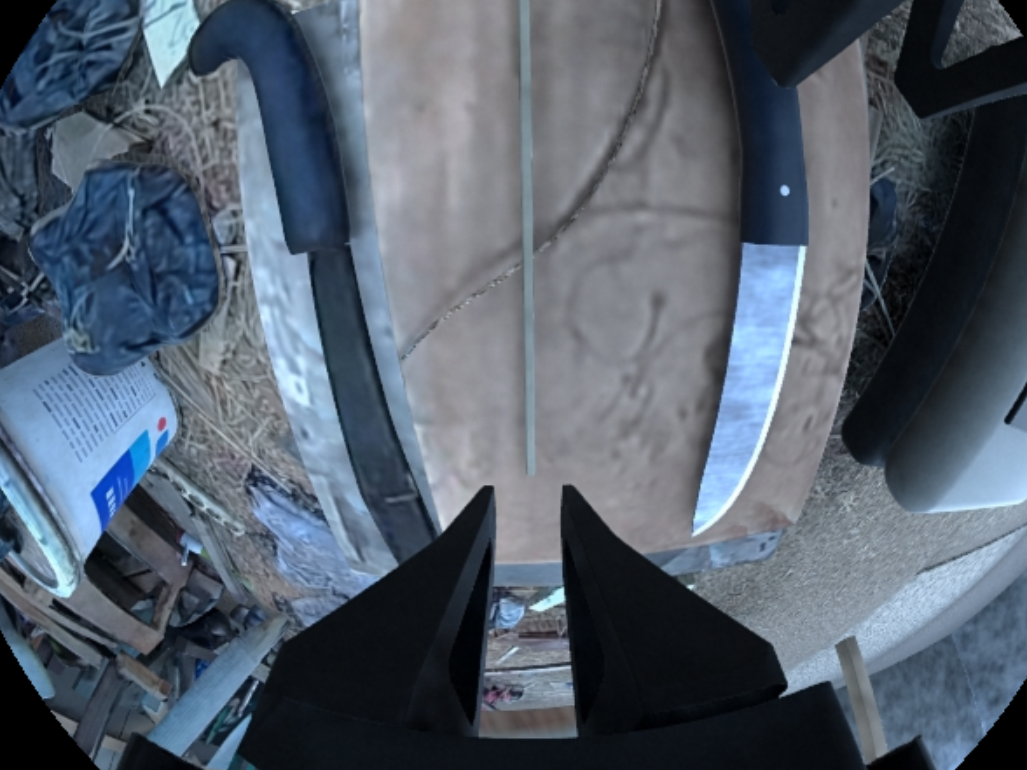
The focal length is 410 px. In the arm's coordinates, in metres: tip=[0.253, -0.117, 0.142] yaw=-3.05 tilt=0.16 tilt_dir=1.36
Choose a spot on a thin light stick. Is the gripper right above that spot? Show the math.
Thin light stick: pixel (524, 198)
Where the gripper would land: (534, 403)
Error right in the image ≈ -0.003 m
Error up in the image ≈ 0.072 m
Image right, in the arm's axes = (cos(yaw), sin(yaw)) = (cos(-3.05), sin(-3.05)) = (-0.996, -0.091)
Image up, in the arm's axes = (-sin(yaw), cos(yaw)) = (0.091, -0.996)
Move = error right × image right + error up × image up = -0.003 × (-0.996, -0.091) + 0.072 × (0.091, -0.996) = (0.010, -0.071) m
Goal = tip + move = (0.253, -0.117) + (0.010, -0.071) = (0.263, -0.188) m
Length of the move = √(0.010² + (-0.071)²) = 0.072 m
Lined up (within 0.02 m)? 0.072 ≥ 0.02, so no
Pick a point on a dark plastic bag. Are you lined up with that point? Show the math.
Dark plastic bag: pixel (145, 227)
Where the gripper would land: (534, 403)
Error right in the image ≈ -0.363 m
Error up in the image ≈ 0.070 m
Image right, in the arm's axes = (cos(yaw), sin(yaw)) = (cos(-3.05), sin(-3.05)) = (-0.996, -0.091)
Image up, in the arm's axes = (-sin(yaw), cos(yaw)) = (0.091, -0.996)
Move = error right × image right + error up × image up = -0.363 × (-0.996, -0.091) + 0.070 × (0.091, -0.996) = (0.368, -0.037) m
Goal = tip + move = (0.253, -0.117) + (0.368, -0.037) = (0.621, -0.154) m
Length of the move = √(0.368² + (-0.037)²) = 0.370 m
Lined up (within 0.02 m)? 0.370 ≥ 0.02, so no
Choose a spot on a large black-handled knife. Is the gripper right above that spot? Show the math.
Large black-handled knife: pixel (315, 158)
Where the gripper would land: (534, 403)
Error right in the image ≈ -0.083 m
Error up in the image ≈ 0.091 m
Image right, in the arm's axes = (cos(yaw), sin(yaw)) = (cos(-3.05), sin(-3.05)) = (-0.996, -0.091)
Image up, in the arm's axes = (-sin(yaw), cos(yaw)) = (0.091, -0.996)
Move = error right × image right + error up × image up = -0.083 × (-0.996, -0.091) + 0.091 × (0.091, -0.996) = (0.091, -0.083) m
Goal = tip + move = (0.253, -0.117) + (0.091, -0.083) = (0.344, -0.200) m
Length of the move = √(0.091² + (-0.083)²) = 0.123 m
Lined up (within 0.02 m)? 0.123 ≥ 0.02, so no
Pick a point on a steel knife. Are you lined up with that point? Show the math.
Steel knife: pixel (772, 222)
Where the gripper would land: (534, 403)
Error right in the image ≈ 0.076 m
Error up in the image ≈ 0.071 m
Image right, in the arm's axes = (cos(yaw), sin(yaw)) = (cos(-3.05), sin(-3.05)) = (-0.996, -0.091)
Image up, in the arm's axes = (-sin(yaw), cos(yaw)) = (0.091, -0.996)
Move = error right × image right + error up × image up = 0.076 × (-0.996, -0.091) + 0.071 × (0.091, -0.996) = (-0.069, -0.078) m
Goal = tip + move = (0.253, -0.117) + (-0.069, -0.078) = (0.184, -0.195) m
Length of the move = √((-0.069)² + (-0.078)²) = 0.104 m
Lined up (within 0.02 m)? 0.104 ≥ 0.02, so no
